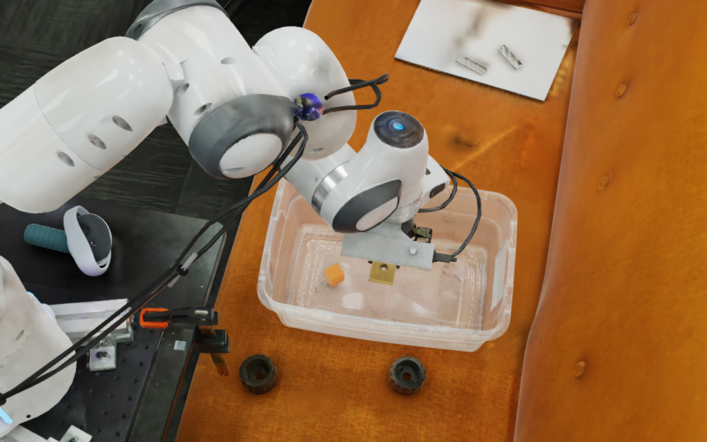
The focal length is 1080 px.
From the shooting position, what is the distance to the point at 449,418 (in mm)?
1747

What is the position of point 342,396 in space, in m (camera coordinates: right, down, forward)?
(-0.017, 0.286, 1.760)

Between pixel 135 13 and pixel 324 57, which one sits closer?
pixel 324 57

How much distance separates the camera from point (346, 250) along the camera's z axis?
1.546m

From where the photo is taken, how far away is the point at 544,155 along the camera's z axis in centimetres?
203.5

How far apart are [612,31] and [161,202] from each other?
1098mm

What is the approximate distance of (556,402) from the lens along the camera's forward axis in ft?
5.165

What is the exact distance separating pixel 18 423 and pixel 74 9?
5.595 ft

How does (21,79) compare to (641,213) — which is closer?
(641,213)

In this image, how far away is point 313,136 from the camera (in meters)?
1.202

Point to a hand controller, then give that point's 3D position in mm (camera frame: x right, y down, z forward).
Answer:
(86, 227), at (-381, 9, 1540)

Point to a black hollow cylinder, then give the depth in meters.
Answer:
[252,370], 1.774 meters

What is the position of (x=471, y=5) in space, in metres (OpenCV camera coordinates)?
(0.241, -0.441, 2.210)

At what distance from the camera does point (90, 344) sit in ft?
3.772

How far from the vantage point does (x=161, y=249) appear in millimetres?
1565

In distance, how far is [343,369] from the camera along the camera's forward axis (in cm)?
178.3

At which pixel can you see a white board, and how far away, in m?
(535, 30), 2.184 m

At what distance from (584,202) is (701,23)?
336 mm

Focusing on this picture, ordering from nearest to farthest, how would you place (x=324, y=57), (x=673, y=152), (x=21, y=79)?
(x=324, y=57), (x=673, y=152), (x=21, y=79)

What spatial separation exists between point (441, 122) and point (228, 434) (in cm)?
71.9
